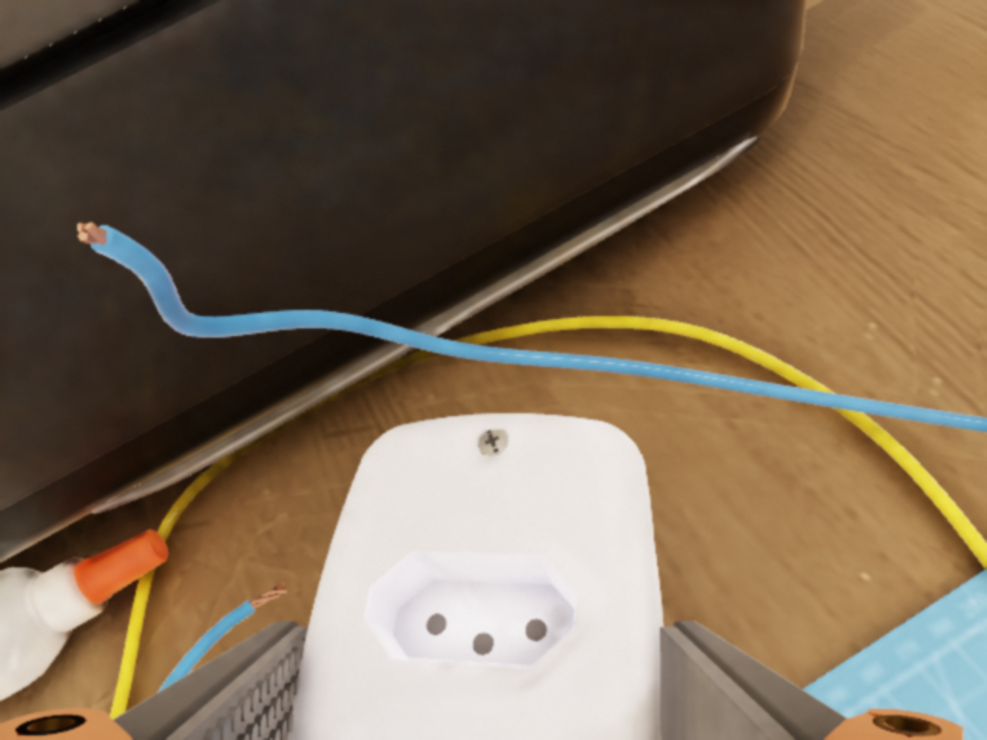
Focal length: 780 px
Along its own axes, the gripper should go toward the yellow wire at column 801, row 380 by 3.6in to the right and 2.5in up.
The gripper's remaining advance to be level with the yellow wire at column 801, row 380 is 2.7in.
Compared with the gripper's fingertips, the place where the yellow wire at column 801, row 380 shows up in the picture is higher.
